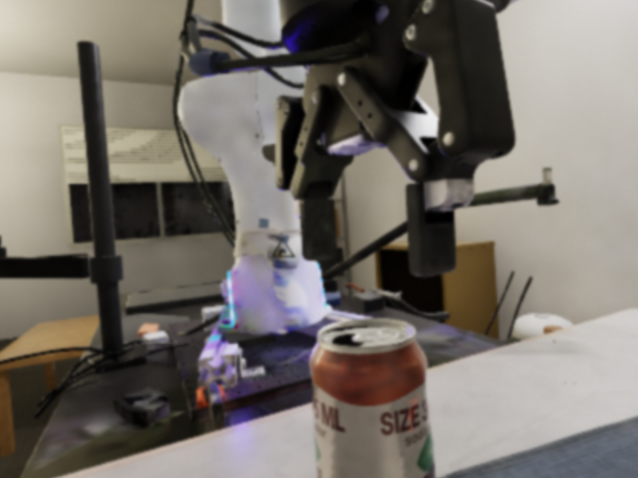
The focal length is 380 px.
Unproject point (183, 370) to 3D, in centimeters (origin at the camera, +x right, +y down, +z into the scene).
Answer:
(-19.1, 18.4, 54.6)

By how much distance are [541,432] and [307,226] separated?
26.5cm

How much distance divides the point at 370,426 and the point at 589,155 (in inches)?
67.30

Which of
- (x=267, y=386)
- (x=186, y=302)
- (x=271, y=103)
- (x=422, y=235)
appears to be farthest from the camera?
(x=186, y=302)

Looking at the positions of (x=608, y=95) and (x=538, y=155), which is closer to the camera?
(x=608, y=95)

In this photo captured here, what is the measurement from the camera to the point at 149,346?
0.685m

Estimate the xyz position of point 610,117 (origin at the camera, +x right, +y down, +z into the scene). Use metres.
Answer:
(1.095, -0.457, 1.382)

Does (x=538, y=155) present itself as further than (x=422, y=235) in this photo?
Yes

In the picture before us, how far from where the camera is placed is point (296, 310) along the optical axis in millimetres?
553

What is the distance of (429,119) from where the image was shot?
0.535 feet

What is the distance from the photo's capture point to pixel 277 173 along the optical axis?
247 mm

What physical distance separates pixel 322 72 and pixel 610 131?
1648 mm

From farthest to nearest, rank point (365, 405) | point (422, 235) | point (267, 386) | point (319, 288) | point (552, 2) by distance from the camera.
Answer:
point (552, 2)
point (319, 288)
point (267, 386)
point (365, 405)
point (422, 235)

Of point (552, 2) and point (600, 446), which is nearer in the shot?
point (600, 446)

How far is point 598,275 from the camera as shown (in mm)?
1473

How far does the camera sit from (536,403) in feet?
1.164

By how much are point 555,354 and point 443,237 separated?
0.425 m

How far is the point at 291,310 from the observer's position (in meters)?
0.549

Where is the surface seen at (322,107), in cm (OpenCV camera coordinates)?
(0.2, -6.7, 19.2)

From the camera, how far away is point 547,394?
0.371 meters

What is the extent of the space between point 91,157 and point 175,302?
0.547 metres

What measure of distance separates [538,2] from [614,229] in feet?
3.370

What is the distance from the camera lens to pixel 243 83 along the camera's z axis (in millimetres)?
546
